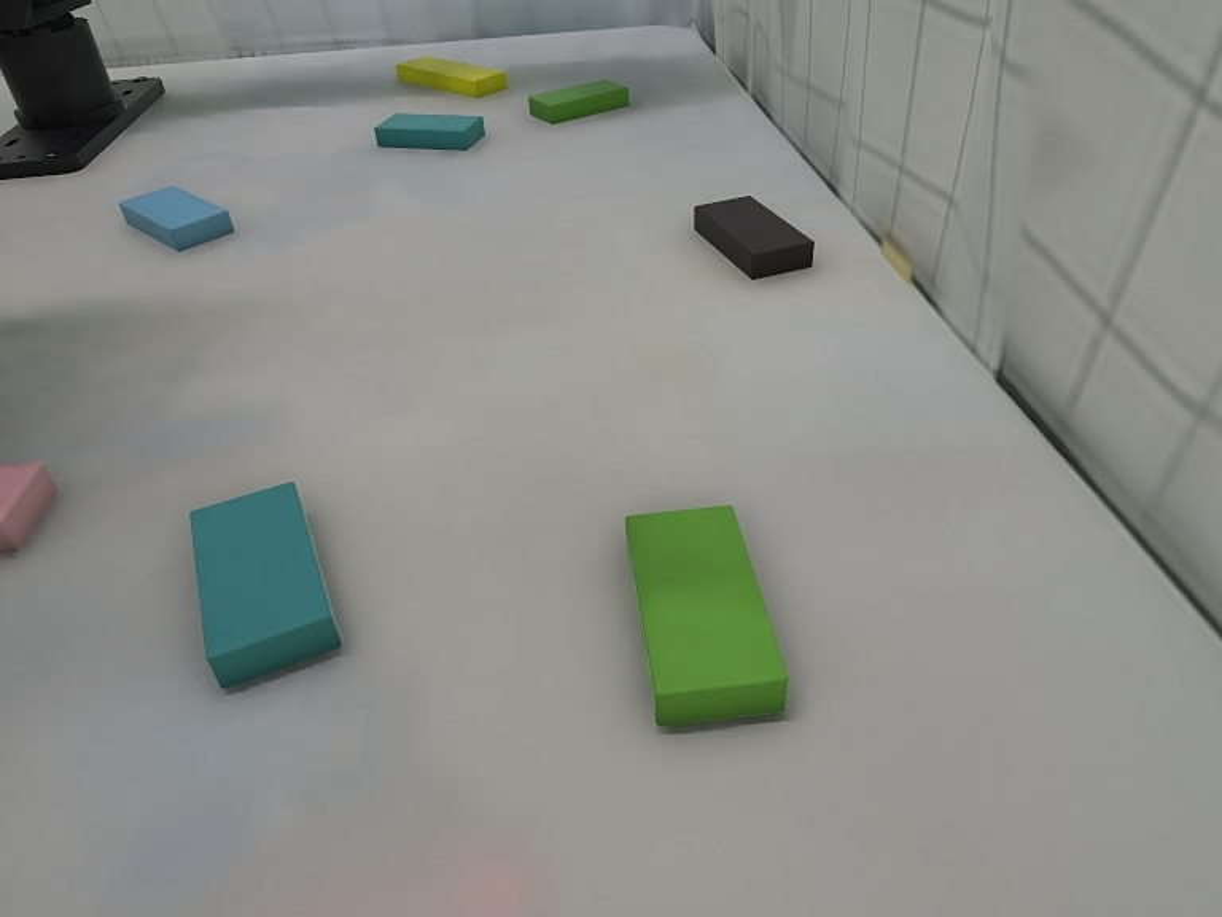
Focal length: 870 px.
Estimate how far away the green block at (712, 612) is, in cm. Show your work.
Real size: about 3.2 cm
Endpoints: (639, 624), (764, 604)
Size in the image = sqrt((764 - 639)^2 + (624 - 604)^2) = 127 px
Depth = focal length * real size / size in the image = 870 * 3.2 / 127 = 21.9 cm
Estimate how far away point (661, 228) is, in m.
0.437
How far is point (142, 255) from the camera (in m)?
0.443
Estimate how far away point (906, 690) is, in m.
0.210
